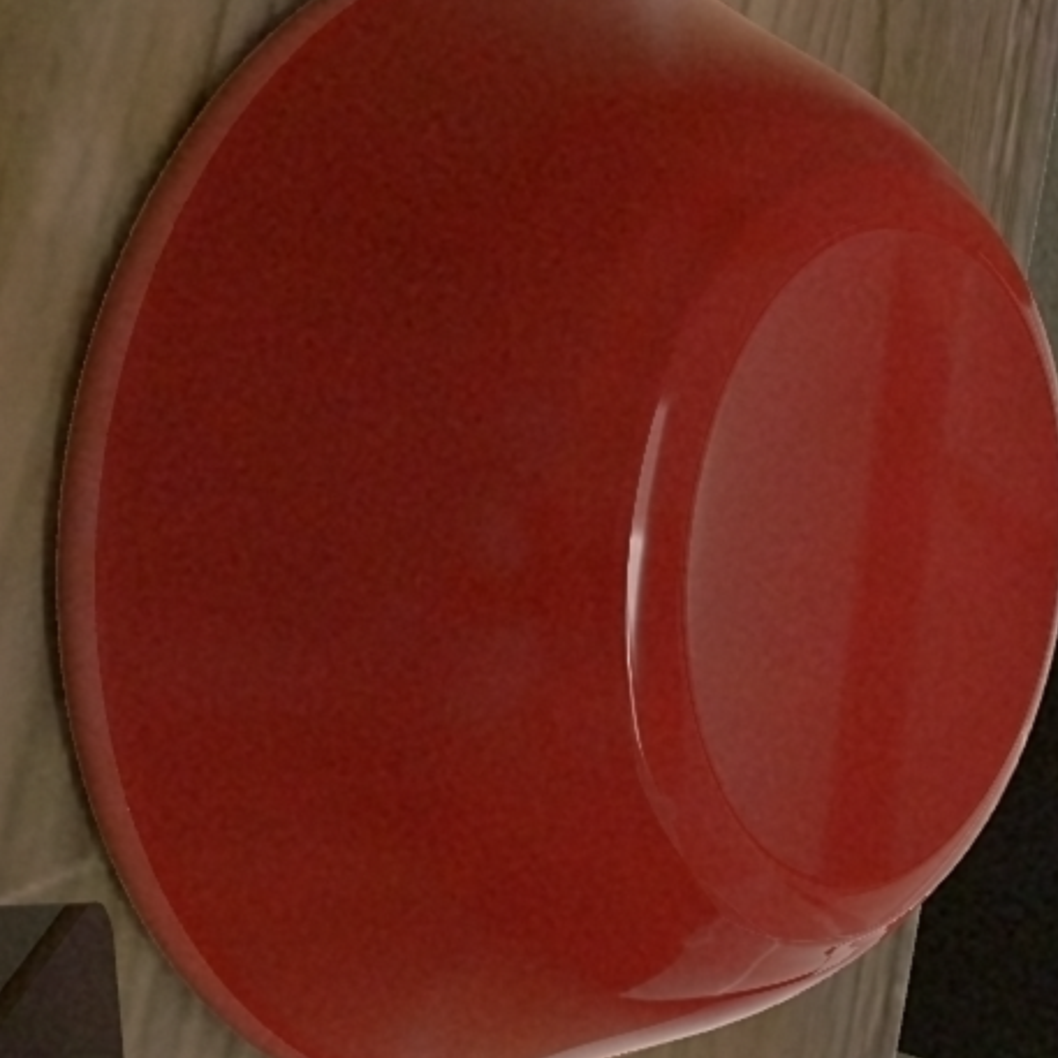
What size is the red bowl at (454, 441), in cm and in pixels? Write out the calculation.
True size ~ 13.5 cm
Edge pixels: (222, 1020), (851, 82)
Size in the image = sqrt((851 - 222)**2 + (1020 - 82)**2) = 1129 px
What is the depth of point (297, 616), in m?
0.22
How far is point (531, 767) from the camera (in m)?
0.22
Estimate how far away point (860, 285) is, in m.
0.25
